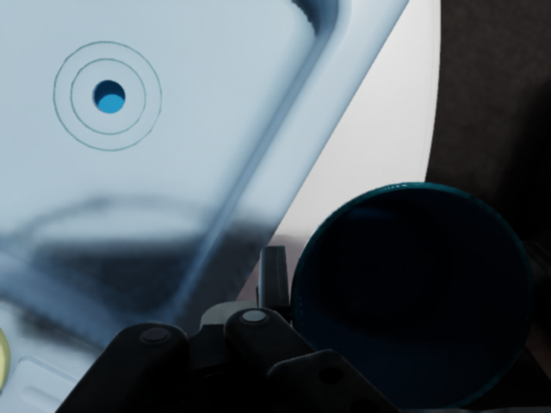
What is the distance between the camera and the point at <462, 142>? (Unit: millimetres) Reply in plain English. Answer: From the viewpoint of this photo, the point at <462, 142> is 1448 millimetres away.
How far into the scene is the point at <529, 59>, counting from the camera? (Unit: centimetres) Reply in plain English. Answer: The camera sees the point at <529, 59> at a depth of 142 centimetres.
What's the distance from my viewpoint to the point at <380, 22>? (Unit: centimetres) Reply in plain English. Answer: From the viewpoint of this photo, the point at <380, 22> is 26 centimetres away.
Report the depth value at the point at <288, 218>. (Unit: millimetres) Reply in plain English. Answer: From the lens, the point at <288, 218> is about 377 millimetres away.
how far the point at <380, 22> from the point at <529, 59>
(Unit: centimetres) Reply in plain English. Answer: The vector from the point at <380, 22> to the point at <529, 59> has a length of 130 centimetres.
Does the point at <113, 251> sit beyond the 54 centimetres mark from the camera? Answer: nope
